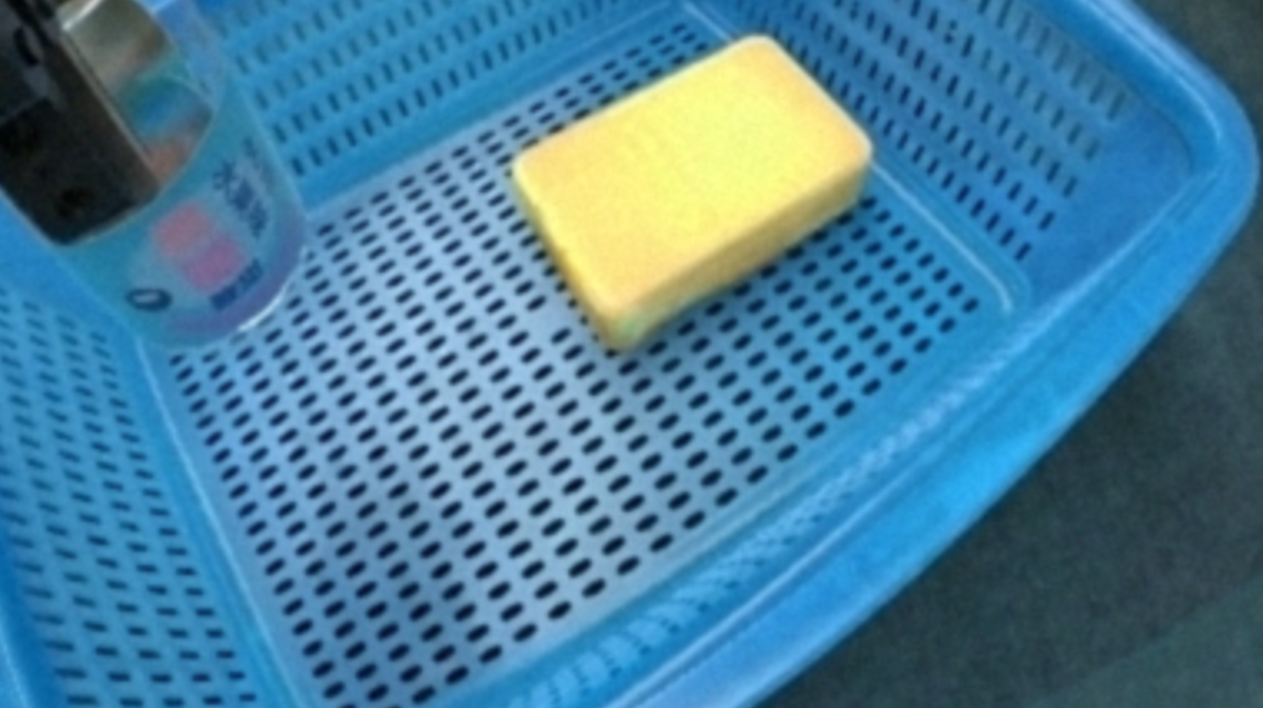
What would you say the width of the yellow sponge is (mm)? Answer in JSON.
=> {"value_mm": 72}
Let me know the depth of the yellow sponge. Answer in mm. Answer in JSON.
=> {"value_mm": 281}
